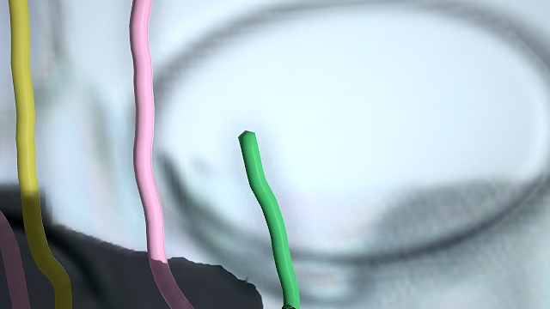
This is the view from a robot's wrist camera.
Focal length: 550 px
**Let me know the depth of the long yellow wire at (27, 158). Report lengths in centimetres.**
Around 9.3 centimeters.

**what depth is the pink wire at (155, 245) at
Report lengths in centimetres.**
The pink wire at (155, 245) sits about 9.7 centimeters away.

**Estimate how far the green wire at (294, 299) lies from the long yellow wire at (27, 158) in the physical scene. Report lengths in centimetres.**
Looks like 5.2 centimeters.

**From the camera, how far is the green wire at (294, 299) (centimetres)?**
Looks like 9.6 centimeters.

**Depth of the spot at (71, 304) from the viewer (centimetres)?**
It's about 9.9 centimeters away.

